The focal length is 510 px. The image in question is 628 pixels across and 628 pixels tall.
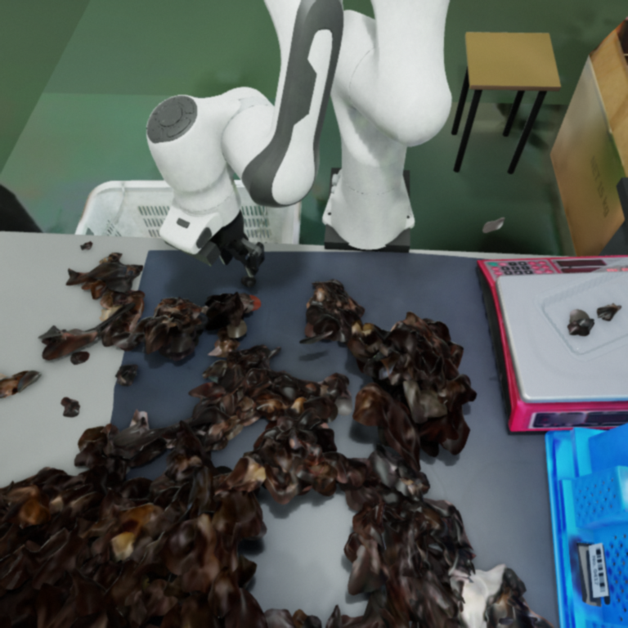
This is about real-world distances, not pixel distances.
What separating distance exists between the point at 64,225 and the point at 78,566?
5.521 ft

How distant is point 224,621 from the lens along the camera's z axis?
66.6cm

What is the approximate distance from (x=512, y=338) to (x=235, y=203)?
1.566ft

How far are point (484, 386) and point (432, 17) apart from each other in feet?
1.882

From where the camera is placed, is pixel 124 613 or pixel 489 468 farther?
pixel 489 468

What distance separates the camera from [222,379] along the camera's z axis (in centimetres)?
90.0

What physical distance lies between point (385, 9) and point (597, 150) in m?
1.353

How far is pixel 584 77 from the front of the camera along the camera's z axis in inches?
71.02

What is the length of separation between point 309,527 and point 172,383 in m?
0.345

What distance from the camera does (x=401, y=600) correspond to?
0.709m

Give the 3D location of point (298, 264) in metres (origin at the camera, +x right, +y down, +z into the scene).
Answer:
(-0.030, -0.099, 1.029)

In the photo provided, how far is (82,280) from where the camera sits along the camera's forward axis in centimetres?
102.4

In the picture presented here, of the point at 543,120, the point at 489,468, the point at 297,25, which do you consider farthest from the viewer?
the point at 543,120

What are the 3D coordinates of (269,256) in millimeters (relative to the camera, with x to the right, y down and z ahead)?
(-91, -117, 1042)

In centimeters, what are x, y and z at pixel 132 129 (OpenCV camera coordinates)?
(-82.9, -84.4, 234.5)

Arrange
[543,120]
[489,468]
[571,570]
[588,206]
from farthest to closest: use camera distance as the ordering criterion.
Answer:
[543,120], [588,206], [489,468], [571,570]

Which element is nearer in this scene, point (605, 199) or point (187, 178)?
point (187, 178)

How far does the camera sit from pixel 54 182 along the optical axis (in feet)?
7.226

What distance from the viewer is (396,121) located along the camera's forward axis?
697mm

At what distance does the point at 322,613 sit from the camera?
0.732m

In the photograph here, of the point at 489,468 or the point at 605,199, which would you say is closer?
the point at 489,468

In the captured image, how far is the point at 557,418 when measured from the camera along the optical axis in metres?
0.801

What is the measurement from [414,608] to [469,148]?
1938 millimetres
